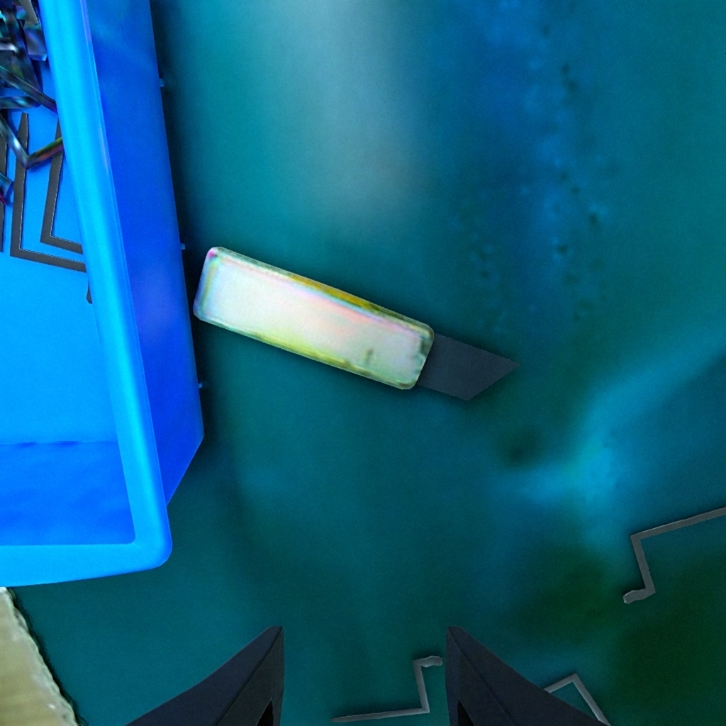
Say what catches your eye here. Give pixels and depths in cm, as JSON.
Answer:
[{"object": "bent metal strip", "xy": [431, 659], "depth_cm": 22.5}]

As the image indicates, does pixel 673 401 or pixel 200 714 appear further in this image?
pixel 673 401

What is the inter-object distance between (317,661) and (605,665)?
12.0cm

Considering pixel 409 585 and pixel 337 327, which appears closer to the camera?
pixel 337 327

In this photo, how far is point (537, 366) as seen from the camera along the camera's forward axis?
0.19 meters

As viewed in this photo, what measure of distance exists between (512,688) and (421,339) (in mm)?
112

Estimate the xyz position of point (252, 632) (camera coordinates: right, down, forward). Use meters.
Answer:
(-0.045, 0.110, 0.224)

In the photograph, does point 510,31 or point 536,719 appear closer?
point 536,719

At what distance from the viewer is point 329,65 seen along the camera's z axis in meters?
0.16

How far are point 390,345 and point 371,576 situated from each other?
0.318ft

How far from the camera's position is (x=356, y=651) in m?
0.23

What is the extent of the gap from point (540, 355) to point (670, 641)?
13.7cm

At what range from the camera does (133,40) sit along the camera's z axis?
0.472 ft

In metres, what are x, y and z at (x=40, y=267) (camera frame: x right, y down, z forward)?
(-0.102, -0.030, 0.174)

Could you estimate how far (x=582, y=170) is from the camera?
0.17 metres

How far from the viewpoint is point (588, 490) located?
20.4 centimetres

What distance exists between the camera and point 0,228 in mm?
170

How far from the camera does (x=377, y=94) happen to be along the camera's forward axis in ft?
0.54
